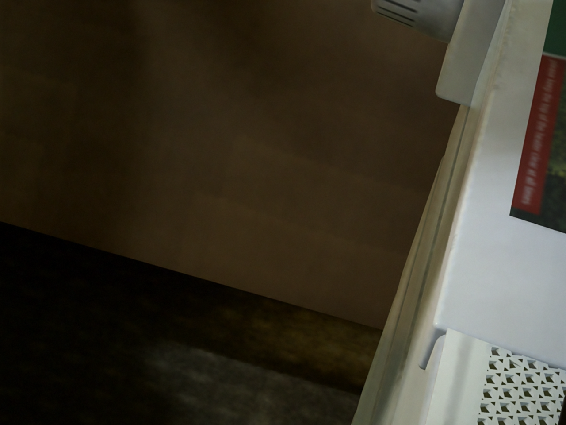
Q1. So how far away from us is point [339, 53] in this picture?
A1. 1114 millimetres

Q2. So how far away from us is point [395, 235] in this picture?
A2. 1187 millimetres

Q3. So how far away from us is point [131, 83] in this picture?
A3. 1154 millimetres

Q4. So how far away from us is point [120, 269] in this picture?
A4. 1363 millimetres

Q5. So how far away from us is point [562, 196] in this picture?
A5. 474 millimetres

Q6. So how far away from us is point [17, 87] in this picture?
A6. 1171 millimetres

Q7. What distance is point [259, 202] from the camera at?
A7. 1191 millimetres

